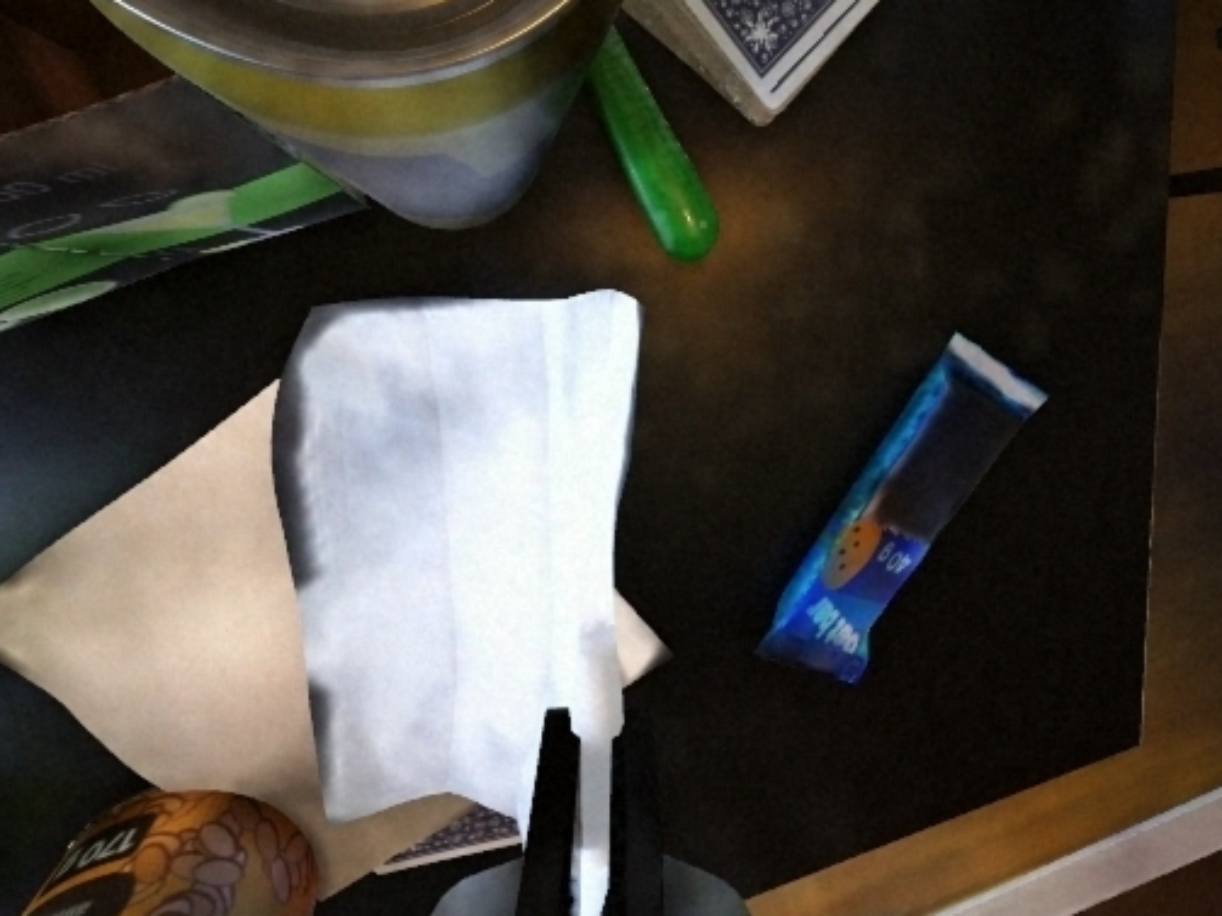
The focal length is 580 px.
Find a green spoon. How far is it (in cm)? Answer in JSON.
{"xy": [640, 120], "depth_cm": 17.9}
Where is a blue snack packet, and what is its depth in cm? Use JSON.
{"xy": [873, 511], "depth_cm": 22.1}
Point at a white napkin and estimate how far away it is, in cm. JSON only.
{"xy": [419, 404], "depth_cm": 18.0}
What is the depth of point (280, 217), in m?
0.147
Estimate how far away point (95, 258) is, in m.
0.130
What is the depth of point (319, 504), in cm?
17.1
